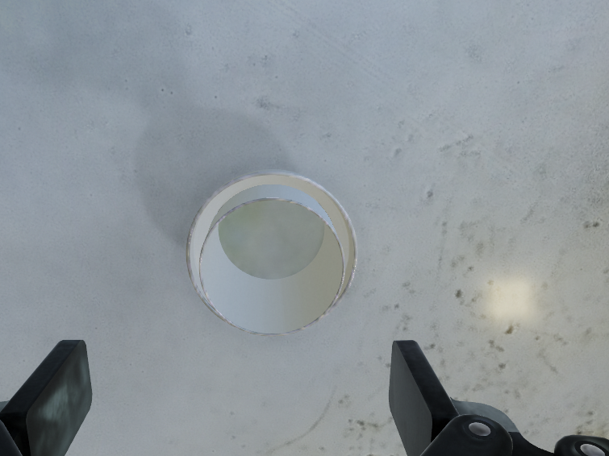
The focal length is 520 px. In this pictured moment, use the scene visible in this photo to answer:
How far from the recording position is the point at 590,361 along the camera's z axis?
0.30 meters

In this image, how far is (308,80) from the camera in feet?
0.81

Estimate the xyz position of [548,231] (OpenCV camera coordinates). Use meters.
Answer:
(0.126, 0.002, 0.277)

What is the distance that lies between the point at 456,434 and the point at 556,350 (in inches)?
8.83

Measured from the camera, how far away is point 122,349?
0.28 metres

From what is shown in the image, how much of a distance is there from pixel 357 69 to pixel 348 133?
0.099 ft

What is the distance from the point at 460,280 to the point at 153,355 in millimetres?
170

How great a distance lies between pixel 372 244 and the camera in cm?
27.4

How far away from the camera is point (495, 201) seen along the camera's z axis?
271 mm

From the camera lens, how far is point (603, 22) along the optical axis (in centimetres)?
25.0

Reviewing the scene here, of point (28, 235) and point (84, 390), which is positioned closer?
point (84, 390)

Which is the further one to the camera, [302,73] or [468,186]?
[468,186]

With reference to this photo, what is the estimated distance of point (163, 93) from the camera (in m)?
0.24

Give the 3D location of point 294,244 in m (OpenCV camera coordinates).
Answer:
(-0.006, 0.009, 0.268)

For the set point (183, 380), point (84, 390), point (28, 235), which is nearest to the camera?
point (84, 390)

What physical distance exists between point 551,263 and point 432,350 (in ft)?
0.25

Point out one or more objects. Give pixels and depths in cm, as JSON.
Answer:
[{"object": "white cap", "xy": [255, 259], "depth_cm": 26.9}]

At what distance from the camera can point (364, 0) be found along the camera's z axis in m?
0.24
